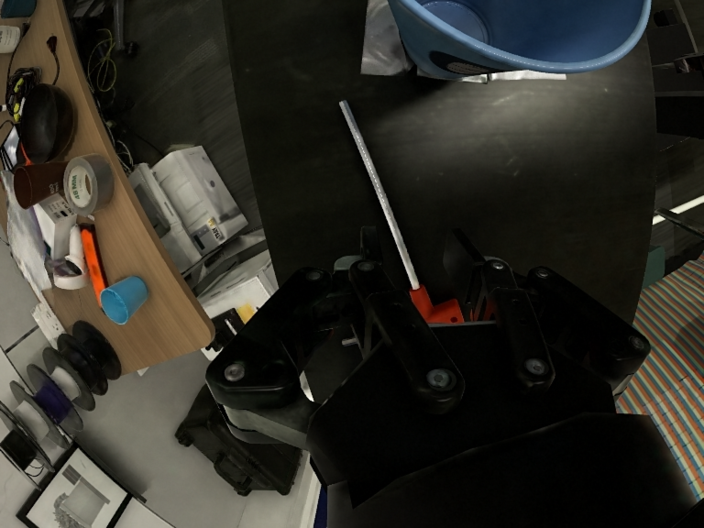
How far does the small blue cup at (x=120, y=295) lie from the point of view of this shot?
49.3 cm
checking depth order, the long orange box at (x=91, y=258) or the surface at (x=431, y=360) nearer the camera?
The surface at (x=431, y=360)
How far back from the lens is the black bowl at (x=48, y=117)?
44.0 cm
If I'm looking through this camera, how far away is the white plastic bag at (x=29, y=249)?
47.7 cm
